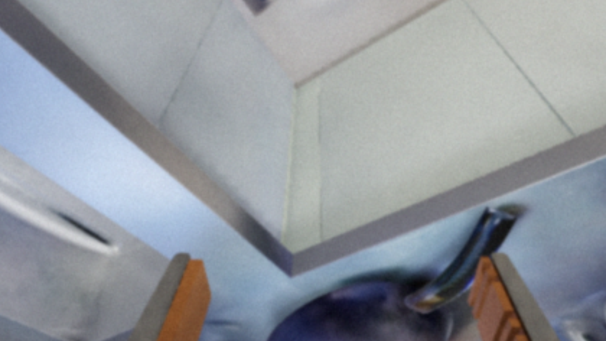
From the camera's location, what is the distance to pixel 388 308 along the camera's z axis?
56.4 centimetres

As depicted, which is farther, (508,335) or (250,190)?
(250,190)

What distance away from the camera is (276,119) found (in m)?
0.900

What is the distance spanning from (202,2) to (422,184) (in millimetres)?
578

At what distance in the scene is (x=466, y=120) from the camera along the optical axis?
24.88 inches

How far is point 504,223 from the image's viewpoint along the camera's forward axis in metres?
0.472

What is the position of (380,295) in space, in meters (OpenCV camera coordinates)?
(0.114, 0.183, 0.568)

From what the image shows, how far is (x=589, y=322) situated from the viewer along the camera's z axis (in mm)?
638

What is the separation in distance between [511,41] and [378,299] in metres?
0.514

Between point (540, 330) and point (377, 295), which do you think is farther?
point (377, 295)

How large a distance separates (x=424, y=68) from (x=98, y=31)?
1.893 ft

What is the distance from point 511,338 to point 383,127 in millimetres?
693

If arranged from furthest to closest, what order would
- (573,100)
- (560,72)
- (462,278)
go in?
(560,72) > (573,100) > (462,278)

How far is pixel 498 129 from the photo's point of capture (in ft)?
1.902

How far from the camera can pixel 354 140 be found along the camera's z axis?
0.780m

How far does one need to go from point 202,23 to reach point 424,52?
1.499ft

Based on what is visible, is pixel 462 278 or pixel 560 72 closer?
pixel 462 278

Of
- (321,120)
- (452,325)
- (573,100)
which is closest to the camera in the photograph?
(573,100)

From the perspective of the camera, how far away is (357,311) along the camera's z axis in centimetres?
55.9

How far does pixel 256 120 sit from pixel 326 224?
0.899 ft

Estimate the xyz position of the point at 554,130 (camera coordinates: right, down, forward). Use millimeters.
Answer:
(342, -53, 519)

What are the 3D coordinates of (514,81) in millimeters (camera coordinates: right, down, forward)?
(343, -143, 627)

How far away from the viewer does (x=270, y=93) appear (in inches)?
36.90
